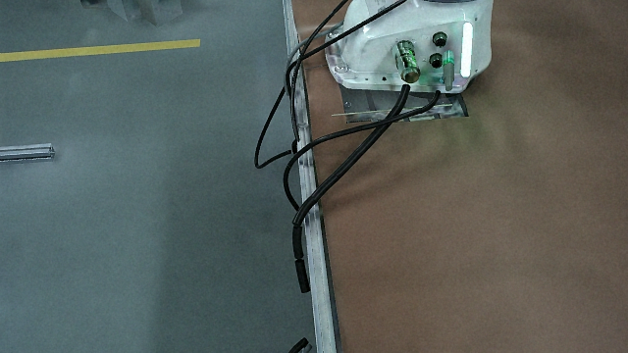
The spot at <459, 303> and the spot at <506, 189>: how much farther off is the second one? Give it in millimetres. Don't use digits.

Ninety-eight millimetres

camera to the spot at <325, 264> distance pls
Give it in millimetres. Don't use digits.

Five hundred eighty-eight millimetres

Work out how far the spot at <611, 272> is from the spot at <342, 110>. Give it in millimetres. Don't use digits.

Three hundred fifty millimetres

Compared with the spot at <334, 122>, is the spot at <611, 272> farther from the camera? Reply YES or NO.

NO

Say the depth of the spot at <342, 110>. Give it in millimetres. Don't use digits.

Seven hundred twenty-three millimetres

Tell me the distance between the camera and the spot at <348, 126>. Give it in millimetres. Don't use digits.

Seven hundred seventeen millimetres

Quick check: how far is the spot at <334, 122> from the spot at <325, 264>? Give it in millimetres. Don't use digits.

Two hundred six millimetres

